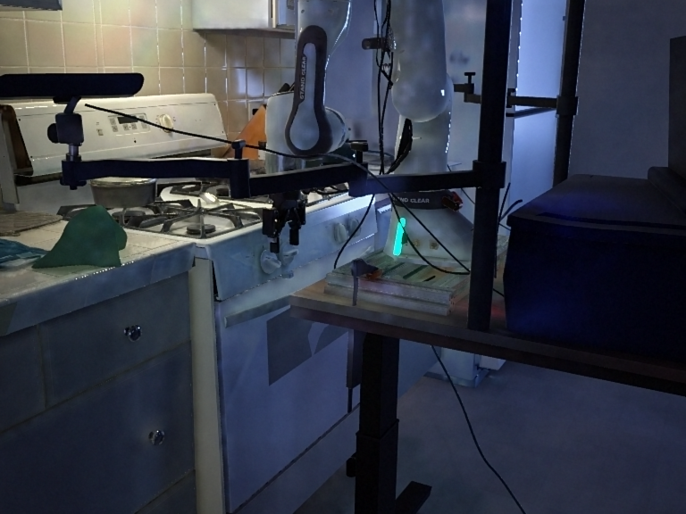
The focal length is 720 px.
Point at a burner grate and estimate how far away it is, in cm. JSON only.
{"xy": [168, 217], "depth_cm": 171.3}
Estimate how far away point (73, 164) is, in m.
0.96
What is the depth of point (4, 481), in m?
1.14
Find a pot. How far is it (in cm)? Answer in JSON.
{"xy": [120, 199], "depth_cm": 169.4}
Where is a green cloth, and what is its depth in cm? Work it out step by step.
Position in the image: (82, 237)
Opposite edges: (79, 213), (79, 265)
Apparent size = 265 - 213 = 52 px
Physical size ≈ 9.9 cm
Depth = focal length · physical size / apparent size = 720 · 9.9 / 52 = 137.1 cm
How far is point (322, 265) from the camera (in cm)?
185.1
